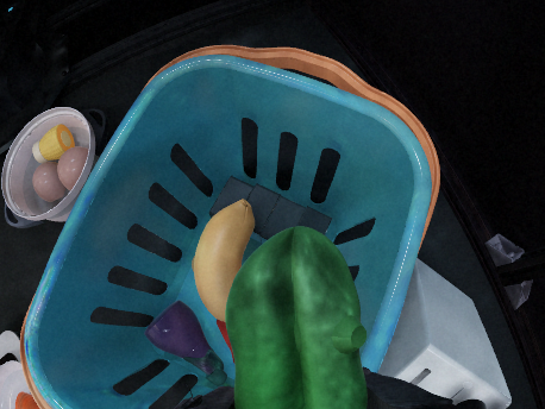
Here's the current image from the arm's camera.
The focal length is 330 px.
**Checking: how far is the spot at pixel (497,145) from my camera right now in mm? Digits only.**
226

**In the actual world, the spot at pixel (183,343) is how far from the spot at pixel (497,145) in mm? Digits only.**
299

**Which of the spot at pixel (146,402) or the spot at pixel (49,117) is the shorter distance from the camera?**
spot at pixel (146,402)

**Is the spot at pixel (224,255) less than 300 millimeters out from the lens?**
yes

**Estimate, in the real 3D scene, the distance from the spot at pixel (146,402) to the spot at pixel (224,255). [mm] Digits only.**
115

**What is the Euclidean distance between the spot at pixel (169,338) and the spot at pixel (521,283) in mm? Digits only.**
296

